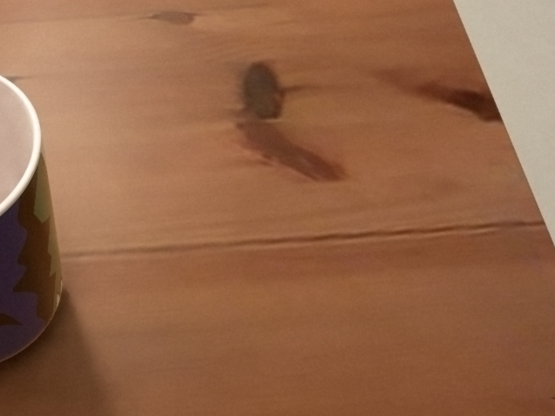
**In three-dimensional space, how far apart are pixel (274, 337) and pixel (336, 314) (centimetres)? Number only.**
2.9

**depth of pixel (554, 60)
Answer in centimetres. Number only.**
153.0

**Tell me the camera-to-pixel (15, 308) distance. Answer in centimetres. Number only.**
26.7

